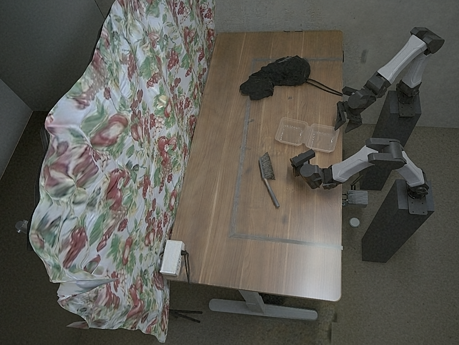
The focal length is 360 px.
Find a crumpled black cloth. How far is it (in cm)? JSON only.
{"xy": [292, 70], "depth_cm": 186.9}
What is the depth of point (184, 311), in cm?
208.3
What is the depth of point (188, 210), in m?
1.647
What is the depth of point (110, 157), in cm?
107.9
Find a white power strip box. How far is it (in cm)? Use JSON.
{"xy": [170, 266], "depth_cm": 148.7}
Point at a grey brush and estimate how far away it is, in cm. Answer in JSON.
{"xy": [268, 170], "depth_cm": 164.7}
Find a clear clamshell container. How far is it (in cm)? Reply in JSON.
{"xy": [318, 141], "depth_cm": 171.4}
